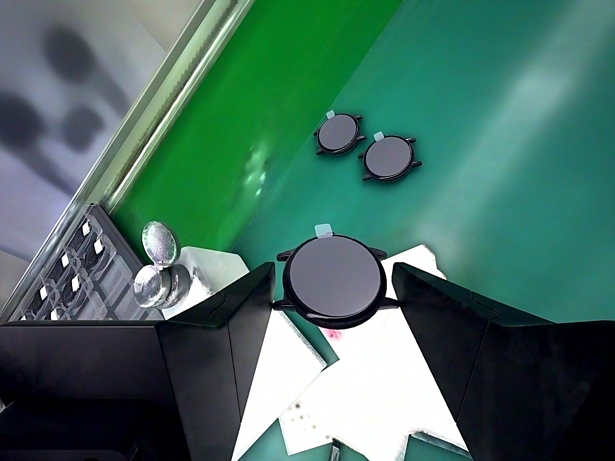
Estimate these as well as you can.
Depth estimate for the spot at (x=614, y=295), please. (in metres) 0.156 metres
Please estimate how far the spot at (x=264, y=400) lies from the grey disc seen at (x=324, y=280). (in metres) 0.185 metres
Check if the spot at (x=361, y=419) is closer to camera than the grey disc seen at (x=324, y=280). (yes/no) No
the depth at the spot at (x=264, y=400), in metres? 0.219 metres
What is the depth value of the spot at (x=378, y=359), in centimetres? 19.4 centimetres
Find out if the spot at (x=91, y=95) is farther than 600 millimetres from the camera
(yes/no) No
